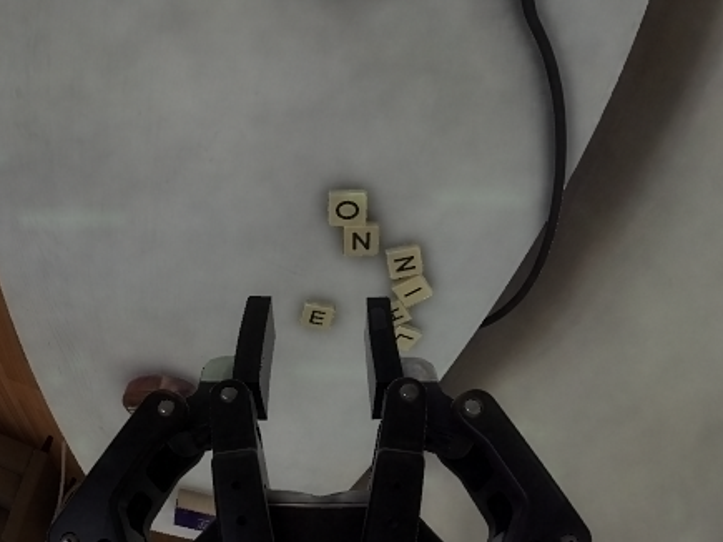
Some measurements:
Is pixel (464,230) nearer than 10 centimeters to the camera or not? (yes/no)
No.
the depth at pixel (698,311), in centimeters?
It's 17.0 centimeters away.
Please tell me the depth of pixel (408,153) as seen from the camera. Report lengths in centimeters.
Pixel (408,153) sits about 19.0 centimeters away.
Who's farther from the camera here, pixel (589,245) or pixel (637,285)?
Pixel (589,245).
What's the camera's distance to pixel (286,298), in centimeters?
Roughly 24.1 centimeters from the viewpoint.
